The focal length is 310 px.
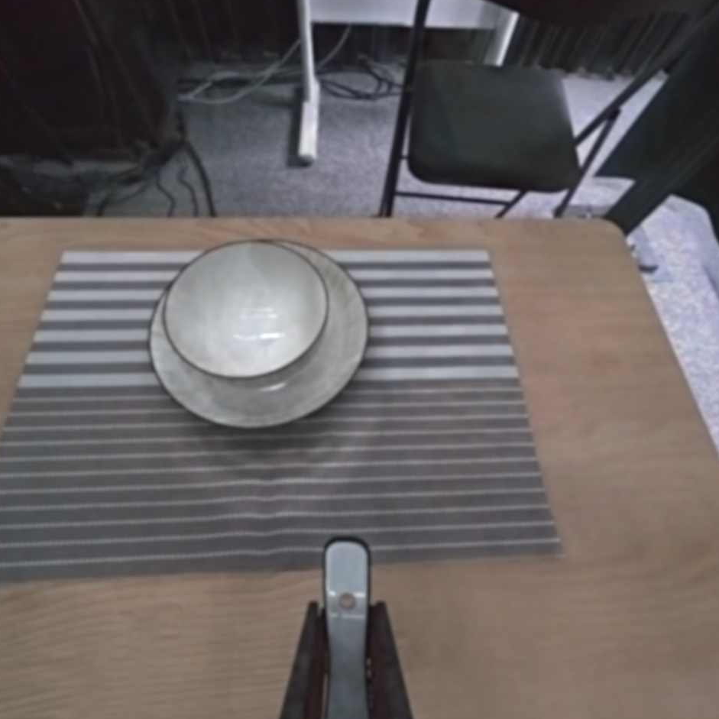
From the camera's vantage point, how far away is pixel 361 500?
23.3 centimetres

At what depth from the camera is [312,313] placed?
263 millimetres

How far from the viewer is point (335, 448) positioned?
25.1 centimetres

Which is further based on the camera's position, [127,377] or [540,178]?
[540,178]

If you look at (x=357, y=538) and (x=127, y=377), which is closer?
(x=357, y=538)

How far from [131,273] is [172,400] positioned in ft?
0.491

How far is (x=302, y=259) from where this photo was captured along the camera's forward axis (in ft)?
0.804

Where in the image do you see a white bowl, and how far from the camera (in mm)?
[250, 325], 279 mm

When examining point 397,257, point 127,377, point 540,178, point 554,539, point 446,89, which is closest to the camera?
point 554,539

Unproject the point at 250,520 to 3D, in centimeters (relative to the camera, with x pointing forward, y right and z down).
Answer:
(22.1, -8.4, 12.7)

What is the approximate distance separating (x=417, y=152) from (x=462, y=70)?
1.030 ft

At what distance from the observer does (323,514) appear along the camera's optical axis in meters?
0.227

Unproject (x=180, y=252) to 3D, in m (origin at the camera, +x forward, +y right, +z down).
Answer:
(0.335, -0.187, -0.106)

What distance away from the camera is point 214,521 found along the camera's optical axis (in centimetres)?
21.9

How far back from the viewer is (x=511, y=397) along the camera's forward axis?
28.3 centimetres

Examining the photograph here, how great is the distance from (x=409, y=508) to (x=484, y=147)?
75.6 cm

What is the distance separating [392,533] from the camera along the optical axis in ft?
0.734

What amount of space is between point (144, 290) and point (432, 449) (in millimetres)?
314
